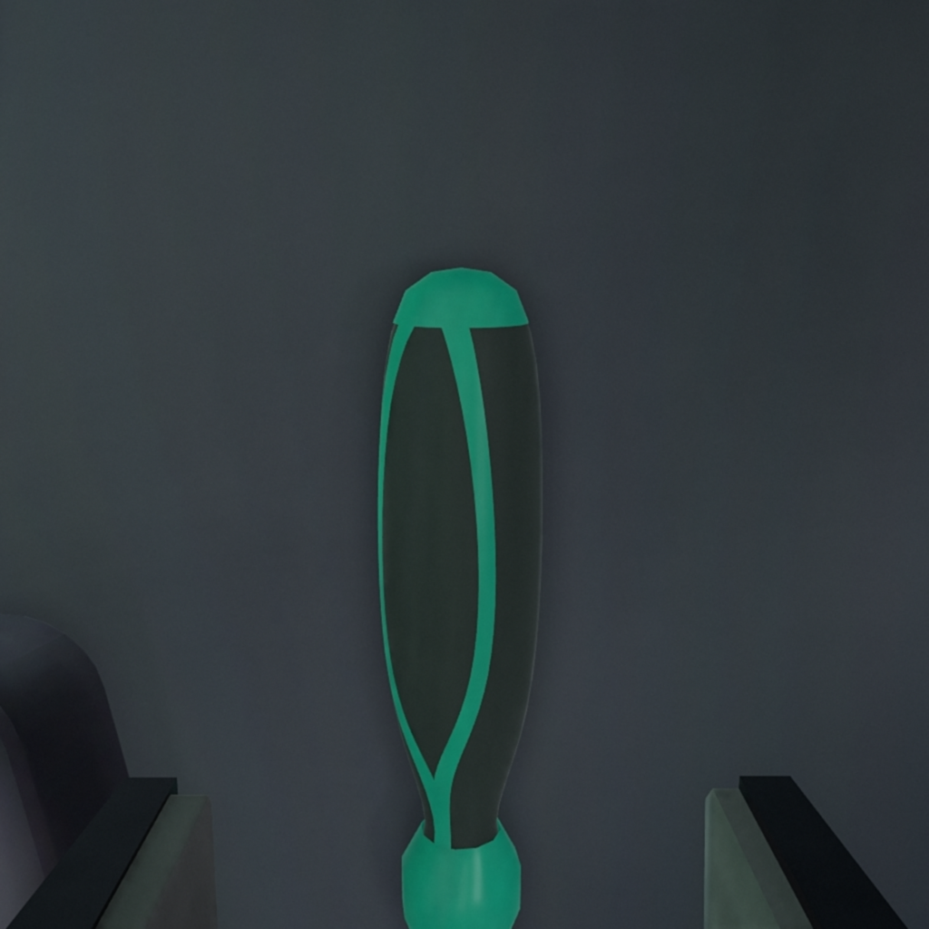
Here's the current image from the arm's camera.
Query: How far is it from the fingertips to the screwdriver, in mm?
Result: approx 40 mm
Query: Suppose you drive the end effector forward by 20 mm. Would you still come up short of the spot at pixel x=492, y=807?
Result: Yes.
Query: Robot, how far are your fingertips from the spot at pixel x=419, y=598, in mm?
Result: Around 40 mm, I'd say.
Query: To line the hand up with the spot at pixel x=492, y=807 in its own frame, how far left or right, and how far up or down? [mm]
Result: Shift 4 mm right and 20 mm down.
